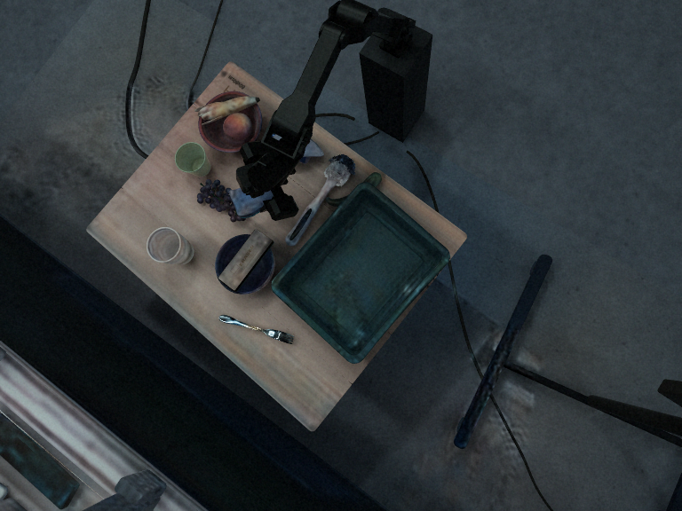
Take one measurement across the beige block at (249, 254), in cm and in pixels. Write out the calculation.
Real span ≈ 14.7 cm
Opposite edges: (226, 285), (265, 235)
Span in the image = √((265 − 226)² + (285 − 235)²) = 63 px
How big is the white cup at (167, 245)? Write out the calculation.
Real span ≈ 10.6 cm
Opposite edges: (146, 245), (191, 245)
Span in the image = 191 − 146 = 45 px
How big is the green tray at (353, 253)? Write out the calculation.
Real span ≈ 34.4 cm
Opposite edges: (311, 327), (409, 215)
Span in the image = √((409 − 311)² + (327 − 215)²) = 149 px
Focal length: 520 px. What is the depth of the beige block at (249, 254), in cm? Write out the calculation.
Depth = focal length × real span / span in the image = 520 × 14.7 / 63 = 121.3 cm
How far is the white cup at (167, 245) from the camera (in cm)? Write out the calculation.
Depth = focal length × real span / span in the image = 520 × 10.6 / 45 = 122.5 cm
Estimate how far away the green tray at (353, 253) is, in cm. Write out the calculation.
Depth = focal length × real span / span in the image = 520 × 34.4 / 149 = 120.1 cm
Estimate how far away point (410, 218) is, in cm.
120.7
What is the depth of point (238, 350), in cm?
127.0
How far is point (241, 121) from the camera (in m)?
1.296
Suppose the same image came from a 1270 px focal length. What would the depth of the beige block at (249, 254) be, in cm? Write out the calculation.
Depth = focal length × real span / span in the image = 1270 × 14.7 / 63 = 296.3 cm
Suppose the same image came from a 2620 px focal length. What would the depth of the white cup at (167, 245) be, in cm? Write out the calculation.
Depth = focal length × real span / span in the image = 2620 × 10.6 / 45 = 617.2 cm
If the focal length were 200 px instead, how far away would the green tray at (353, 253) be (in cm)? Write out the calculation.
Depth = focal length × real span / span in the image = 200 × 34.4 / 149 = 46.2 cm
